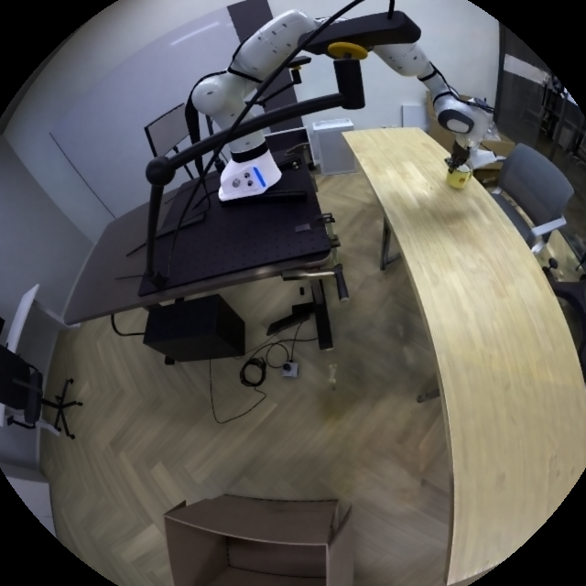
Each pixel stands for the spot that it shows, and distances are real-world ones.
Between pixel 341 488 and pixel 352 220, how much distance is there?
1737 millimetres

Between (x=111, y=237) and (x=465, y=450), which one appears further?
(x=111, y=237)

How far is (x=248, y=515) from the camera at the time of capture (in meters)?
0.613

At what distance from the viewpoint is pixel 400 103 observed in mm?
1625

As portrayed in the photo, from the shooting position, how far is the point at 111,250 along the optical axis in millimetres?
875

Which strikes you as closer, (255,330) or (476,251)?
(476,251)

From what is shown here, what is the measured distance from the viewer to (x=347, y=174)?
2054mm

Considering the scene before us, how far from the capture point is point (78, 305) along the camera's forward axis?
739 mm

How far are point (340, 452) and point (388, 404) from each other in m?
0.336

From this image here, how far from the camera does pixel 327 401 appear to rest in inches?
42.89

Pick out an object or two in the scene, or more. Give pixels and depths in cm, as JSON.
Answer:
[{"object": "mug", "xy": [455, 178], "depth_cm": 68.1}, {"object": "grey office chair", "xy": [541, 202], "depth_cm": 64.4}]

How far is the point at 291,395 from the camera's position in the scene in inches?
45.21

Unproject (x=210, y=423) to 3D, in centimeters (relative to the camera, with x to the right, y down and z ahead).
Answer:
(-47.4, 74.6, 114.5)

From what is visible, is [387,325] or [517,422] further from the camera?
[387,325]

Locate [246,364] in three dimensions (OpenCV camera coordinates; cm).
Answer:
(-26.2, 40.7, 127.2)

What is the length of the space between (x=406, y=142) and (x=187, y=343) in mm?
1582

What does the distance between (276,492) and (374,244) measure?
63.71 inches

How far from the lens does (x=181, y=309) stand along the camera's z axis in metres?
1.151
